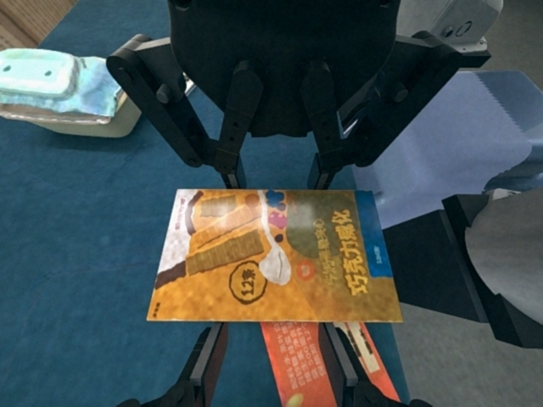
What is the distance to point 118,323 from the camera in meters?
0.190

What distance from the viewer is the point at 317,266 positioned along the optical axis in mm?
106

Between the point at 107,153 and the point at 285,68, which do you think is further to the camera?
the point at 107,153

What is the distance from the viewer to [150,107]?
76 millimetres

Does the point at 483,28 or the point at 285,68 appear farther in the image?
the point at 483,28

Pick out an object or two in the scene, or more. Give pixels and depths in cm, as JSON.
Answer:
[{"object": "flat yellow-brown box", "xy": [330, 268], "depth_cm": 10.6}]

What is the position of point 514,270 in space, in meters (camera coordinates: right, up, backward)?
(0.251, -0.070, -0.168)

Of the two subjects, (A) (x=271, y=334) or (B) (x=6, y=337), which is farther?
(B) (x=6, y=337)

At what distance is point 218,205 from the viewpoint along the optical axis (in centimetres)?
12.1

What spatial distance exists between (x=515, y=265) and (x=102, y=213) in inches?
20.05

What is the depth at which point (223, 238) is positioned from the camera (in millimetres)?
112

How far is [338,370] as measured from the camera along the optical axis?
3.13 inches

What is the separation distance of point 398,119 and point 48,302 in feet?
1.277

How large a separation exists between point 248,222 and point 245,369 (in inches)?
6.83

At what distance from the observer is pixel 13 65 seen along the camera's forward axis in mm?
225

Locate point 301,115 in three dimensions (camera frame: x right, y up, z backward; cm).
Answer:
(1.5, 4.3, -8.0)

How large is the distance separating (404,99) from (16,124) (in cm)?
60.0

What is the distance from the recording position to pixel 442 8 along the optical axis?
296 mm
